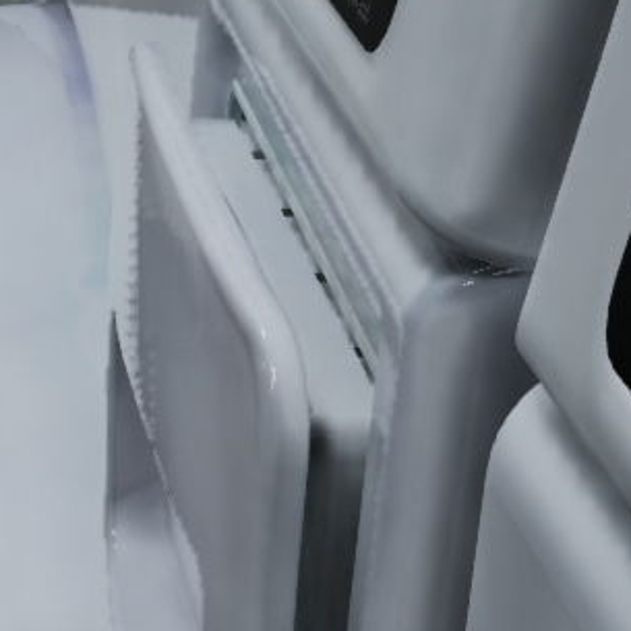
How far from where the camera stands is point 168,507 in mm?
411

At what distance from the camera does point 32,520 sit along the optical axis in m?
0.473

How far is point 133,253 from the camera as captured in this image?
0.369 m

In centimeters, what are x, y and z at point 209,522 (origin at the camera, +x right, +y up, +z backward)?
(-1.2, -2.3, -30.7)

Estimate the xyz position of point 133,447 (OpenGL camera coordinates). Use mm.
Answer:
(-28, -20, -413)

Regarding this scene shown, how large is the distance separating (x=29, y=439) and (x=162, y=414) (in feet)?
0.508

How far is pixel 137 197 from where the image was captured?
368 mm

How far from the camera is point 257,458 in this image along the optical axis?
0.286 meters

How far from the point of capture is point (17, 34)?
0.615m

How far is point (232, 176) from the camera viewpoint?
37.8cm

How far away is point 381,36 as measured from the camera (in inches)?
11.28

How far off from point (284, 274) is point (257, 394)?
0.058m

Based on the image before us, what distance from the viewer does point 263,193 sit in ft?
1.223

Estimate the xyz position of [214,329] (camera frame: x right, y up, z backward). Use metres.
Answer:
(-0.011, -0.002, -0.307)
